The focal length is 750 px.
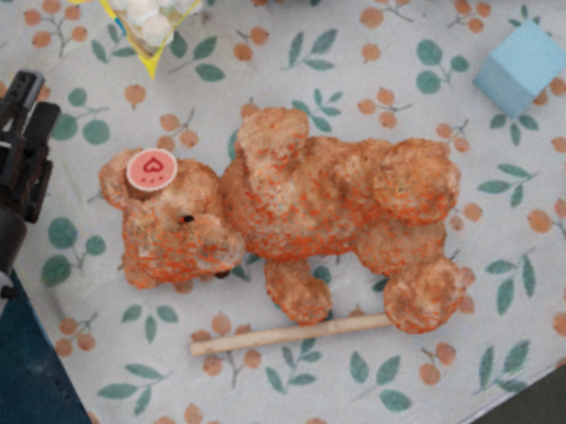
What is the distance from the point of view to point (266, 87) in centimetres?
89.9

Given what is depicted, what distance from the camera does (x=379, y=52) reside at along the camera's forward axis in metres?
0.915

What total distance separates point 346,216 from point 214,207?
0.438 ft

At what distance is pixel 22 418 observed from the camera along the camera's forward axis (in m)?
0.792

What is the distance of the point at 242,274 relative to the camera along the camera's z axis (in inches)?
32.93

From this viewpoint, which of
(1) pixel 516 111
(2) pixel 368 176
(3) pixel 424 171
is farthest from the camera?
(1) pixel 516 111

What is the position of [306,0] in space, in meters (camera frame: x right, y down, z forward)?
(0.029, -0.261, 0.934)

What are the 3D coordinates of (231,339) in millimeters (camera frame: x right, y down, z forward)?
(-55, 136, 801)

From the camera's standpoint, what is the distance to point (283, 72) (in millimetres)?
905

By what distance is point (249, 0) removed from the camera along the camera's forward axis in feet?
3.054

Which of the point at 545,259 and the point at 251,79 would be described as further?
the point at 251,79

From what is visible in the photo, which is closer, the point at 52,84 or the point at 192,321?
the point at 192,321

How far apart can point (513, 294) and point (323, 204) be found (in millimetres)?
258

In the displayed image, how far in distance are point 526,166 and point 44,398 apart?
600 millimetres

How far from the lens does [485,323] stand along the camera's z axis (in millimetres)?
825

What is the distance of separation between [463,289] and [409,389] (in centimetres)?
14.7

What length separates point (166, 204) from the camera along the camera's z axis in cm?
74.2

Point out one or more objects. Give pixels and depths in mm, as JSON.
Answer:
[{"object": "orange-brown plush toy", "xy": [338, 197], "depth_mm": 747}, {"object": "blue cube", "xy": [521, 67], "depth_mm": 836}, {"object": "wooden stick", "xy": [341, 326], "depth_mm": 806}]
